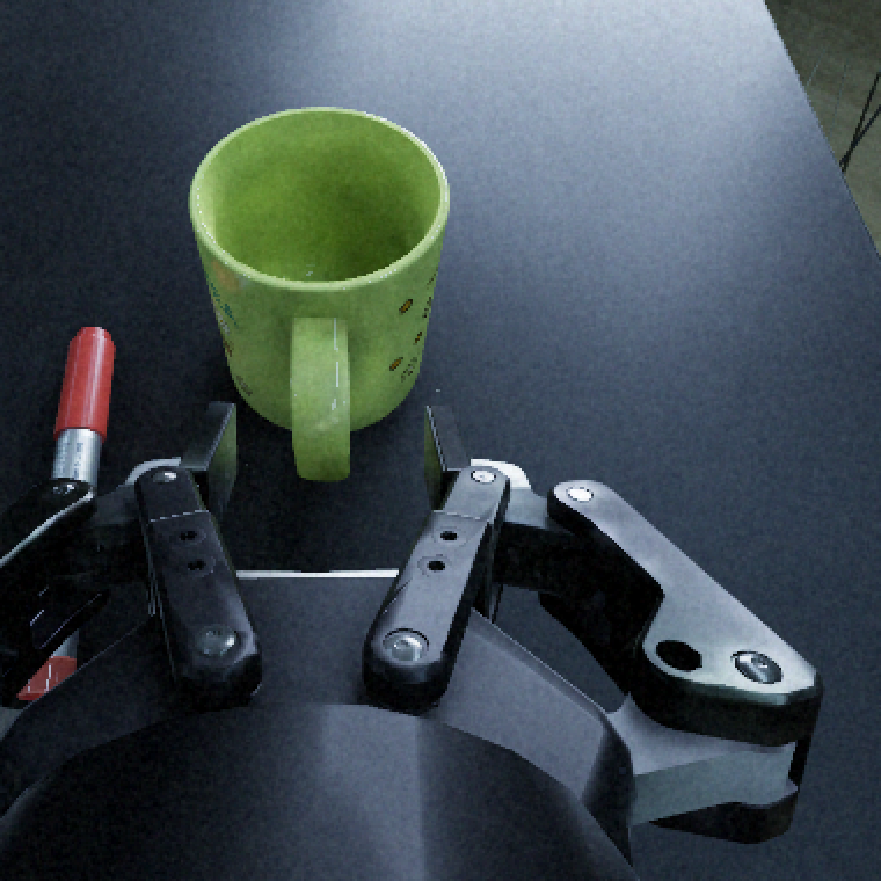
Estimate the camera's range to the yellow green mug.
approximately 29.0cm
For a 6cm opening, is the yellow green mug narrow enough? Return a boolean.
false
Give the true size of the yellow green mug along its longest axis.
approximately 12.2cm
